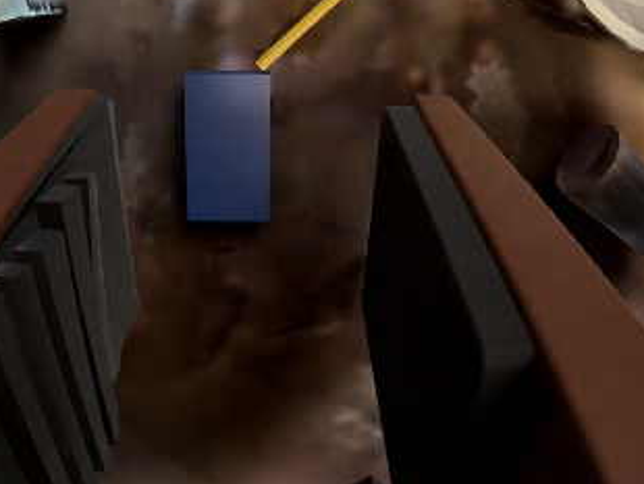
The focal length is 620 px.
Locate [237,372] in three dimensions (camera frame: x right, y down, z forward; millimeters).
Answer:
(-12, 19, 89)

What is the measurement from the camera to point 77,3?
0.222 feet

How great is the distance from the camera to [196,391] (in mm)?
90

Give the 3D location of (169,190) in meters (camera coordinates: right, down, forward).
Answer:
(-0.020, -0.007, 0.078)

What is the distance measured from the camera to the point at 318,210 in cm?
8.1

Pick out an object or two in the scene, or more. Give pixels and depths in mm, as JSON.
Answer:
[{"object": "small blue block", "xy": [221, 123], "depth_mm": 71}]

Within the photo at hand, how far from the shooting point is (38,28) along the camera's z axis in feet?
0.22

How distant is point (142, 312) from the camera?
0.277 ft

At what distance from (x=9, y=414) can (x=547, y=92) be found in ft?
0.24

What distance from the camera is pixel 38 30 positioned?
0.225 ft

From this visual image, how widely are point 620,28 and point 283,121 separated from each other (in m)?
0.04

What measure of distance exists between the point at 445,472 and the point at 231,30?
0.184 feet

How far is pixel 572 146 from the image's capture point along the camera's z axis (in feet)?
0.26

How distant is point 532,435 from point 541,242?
0.043 feet

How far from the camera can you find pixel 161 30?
7.0 cm
